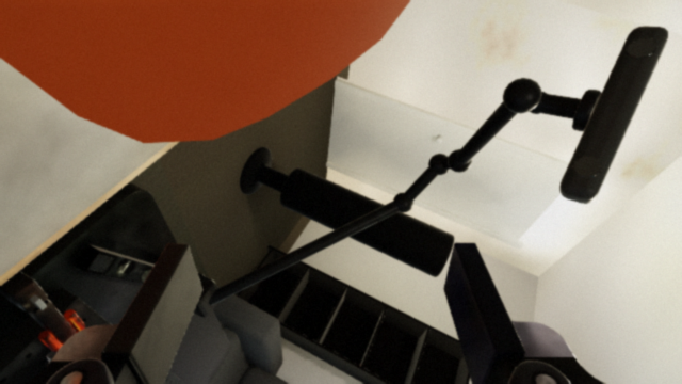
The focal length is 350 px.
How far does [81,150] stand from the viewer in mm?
315

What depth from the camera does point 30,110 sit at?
26.4cm

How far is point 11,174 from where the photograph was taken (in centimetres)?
27.0

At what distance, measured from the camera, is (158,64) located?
23mm

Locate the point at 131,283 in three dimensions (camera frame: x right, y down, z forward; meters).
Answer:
(-0.295, 0.129, 0.488)

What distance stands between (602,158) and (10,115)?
0.476 meters

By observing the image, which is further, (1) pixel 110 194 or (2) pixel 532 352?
(1) pixel 110 194

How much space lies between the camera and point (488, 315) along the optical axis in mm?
87

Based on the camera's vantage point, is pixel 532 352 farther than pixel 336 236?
No

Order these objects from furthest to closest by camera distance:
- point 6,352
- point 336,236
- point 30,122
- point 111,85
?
point 336,236 → point 6,352 → point 30,122 → point 111,85

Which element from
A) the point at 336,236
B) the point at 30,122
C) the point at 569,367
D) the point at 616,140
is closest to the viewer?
the point at 569,367

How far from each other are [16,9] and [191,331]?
820mm

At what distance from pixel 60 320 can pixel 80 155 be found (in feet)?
0.574

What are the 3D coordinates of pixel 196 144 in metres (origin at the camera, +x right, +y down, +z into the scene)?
(-0.685, -0.225, 1.640)

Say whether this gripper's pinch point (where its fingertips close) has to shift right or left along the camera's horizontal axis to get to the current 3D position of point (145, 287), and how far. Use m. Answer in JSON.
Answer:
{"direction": "left", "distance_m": 0.047}

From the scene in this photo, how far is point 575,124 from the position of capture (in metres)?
0.331

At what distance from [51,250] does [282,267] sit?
30.9 centimetres

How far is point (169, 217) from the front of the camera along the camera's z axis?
167.6 centimetres

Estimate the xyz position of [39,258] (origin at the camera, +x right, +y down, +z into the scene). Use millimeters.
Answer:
(-312, 69, 358)

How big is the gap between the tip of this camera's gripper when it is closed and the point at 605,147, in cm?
30.5

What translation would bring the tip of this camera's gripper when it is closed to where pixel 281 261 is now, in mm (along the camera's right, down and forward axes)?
(-93, 98, 457)

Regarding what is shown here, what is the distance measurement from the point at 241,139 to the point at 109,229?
1.633m

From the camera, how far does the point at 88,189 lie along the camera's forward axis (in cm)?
33.8

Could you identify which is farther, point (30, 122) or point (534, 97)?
point (534, 97)

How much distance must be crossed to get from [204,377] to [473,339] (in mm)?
992

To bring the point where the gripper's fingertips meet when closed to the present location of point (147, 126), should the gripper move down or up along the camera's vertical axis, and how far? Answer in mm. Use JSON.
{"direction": "up", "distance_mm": 24}

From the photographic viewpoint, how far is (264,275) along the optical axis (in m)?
0.582
